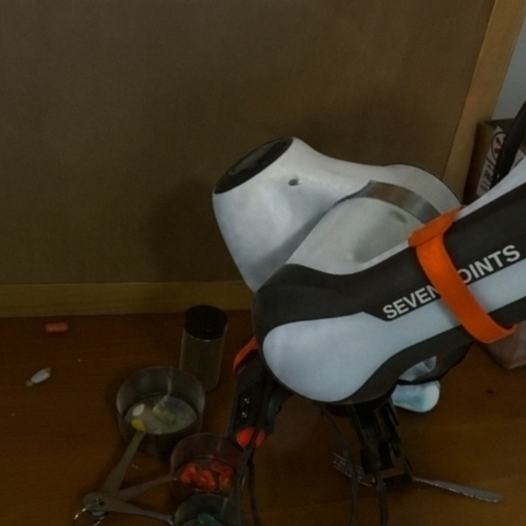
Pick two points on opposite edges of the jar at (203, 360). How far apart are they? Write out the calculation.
Physical span: about 4.2 cm
Edges: (180, 357), (220, 363)
Apparent span = sqrt((220 - 180)^2 + (363 - 357)^2) = 40 px
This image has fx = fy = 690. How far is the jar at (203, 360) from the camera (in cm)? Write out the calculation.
Depth = focal length * physical span / apparent span = 690 * 4.2 / 40 = 72.5 cm
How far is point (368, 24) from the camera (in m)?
0.708
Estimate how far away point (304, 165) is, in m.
0.467
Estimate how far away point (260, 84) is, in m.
0.710
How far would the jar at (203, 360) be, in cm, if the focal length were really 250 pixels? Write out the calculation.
Depth = focal length * physical span / apparent span = 250 * 4.2 / 40 = 26.2 cm
